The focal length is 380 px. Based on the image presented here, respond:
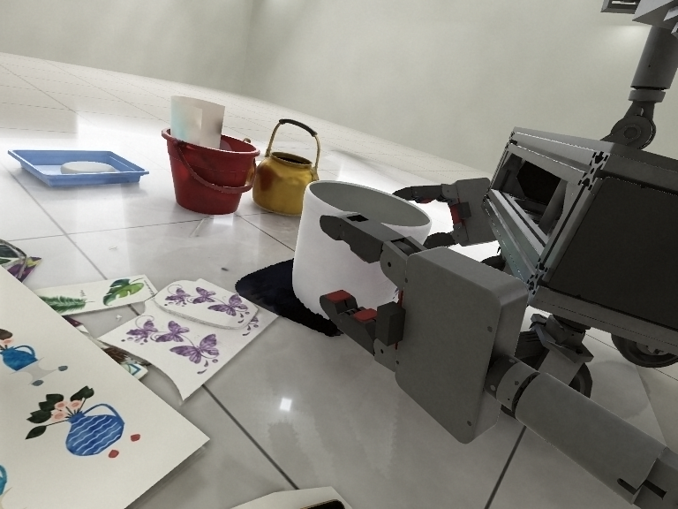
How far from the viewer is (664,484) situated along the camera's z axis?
247 millimetres

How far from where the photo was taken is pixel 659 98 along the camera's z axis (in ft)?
2.750

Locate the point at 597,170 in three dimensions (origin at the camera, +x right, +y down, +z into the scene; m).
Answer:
(0.259, -0.085, 0.378)

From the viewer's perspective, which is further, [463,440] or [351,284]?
[351,284]

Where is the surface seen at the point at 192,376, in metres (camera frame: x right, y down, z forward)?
(-0.193, 0.161, 0.497)

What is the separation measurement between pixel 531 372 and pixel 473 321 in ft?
0.206

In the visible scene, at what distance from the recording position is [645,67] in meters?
0.833

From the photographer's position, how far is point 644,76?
83.7 centimetres

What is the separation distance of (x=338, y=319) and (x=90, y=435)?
1.047 ft

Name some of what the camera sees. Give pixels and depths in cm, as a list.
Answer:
- butterfly decal sheet (171, 332): 56.3 cm
- dark navy cloth (277, 284): 76.5 cm
- gold kettle (285, 180): 109.7 cm
- blue tray (48, 172): 98.5 cm
- red bucket (207, 188): 96.3 cm

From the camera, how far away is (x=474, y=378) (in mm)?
350

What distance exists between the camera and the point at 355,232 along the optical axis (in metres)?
0.472

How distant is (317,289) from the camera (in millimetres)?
670

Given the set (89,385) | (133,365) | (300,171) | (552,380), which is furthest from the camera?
(300,171)

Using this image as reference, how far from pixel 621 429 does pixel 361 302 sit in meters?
0.429

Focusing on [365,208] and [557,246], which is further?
[365,208]

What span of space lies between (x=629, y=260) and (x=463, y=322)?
19.5 centimetres

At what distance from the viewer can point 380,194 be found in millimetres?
814
